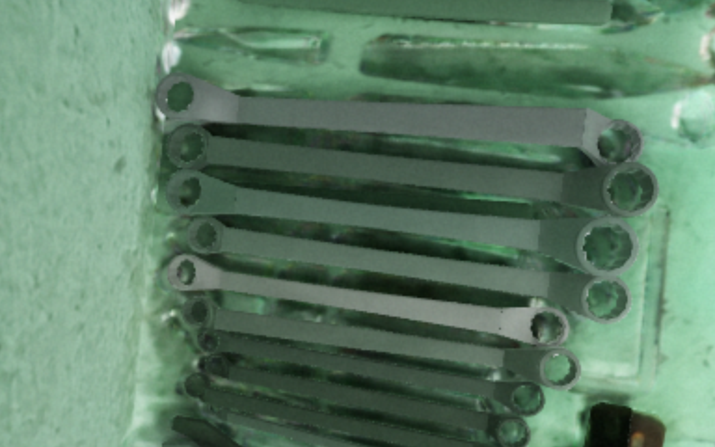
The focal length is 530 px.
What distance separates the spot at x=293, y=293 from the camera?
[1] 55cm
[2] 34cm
[2] 34cm

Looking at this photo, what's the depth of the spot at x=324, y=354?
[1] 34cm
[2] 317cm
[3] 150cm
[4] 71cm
[1] 34cm

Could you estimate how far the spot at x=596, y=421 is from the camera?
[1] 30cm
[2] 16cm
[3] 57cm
[1] 30cm

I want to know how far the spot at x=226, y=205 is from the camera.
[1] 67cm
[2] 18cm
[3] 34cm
[3] 34cm

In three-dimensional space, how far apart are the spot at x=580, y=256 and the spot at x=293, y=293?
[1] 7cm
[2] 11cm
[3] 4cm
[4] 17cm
[4] 17cm

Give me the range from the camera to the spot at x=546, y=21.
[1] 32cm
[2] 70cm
[1] 32cm

